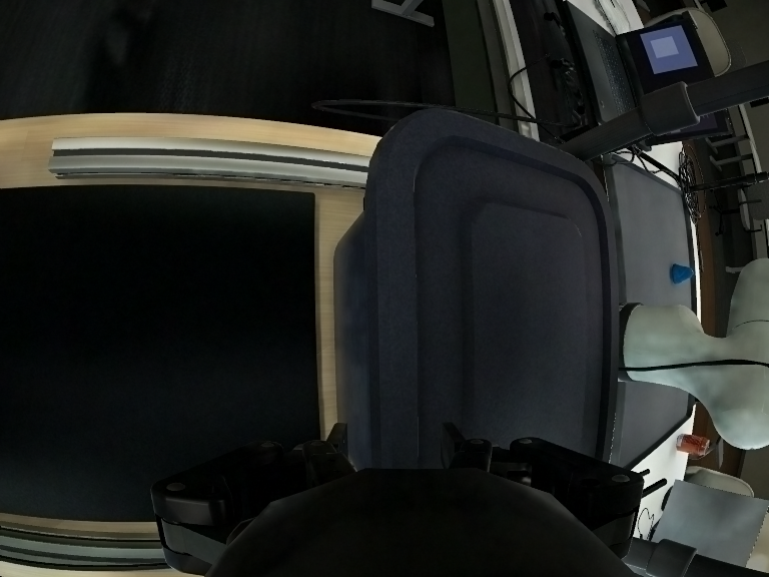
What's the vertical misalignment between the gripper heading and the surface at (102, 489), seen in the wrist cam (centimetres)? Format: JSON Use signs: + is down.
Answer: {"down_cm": 14}
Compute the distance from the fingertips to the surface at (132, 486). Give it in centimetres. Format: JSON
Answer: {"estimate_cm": 35}
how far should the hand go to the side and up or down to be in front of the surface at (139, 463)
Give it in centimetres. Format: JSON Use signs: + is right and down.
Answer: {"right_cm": -28, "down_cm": 10}
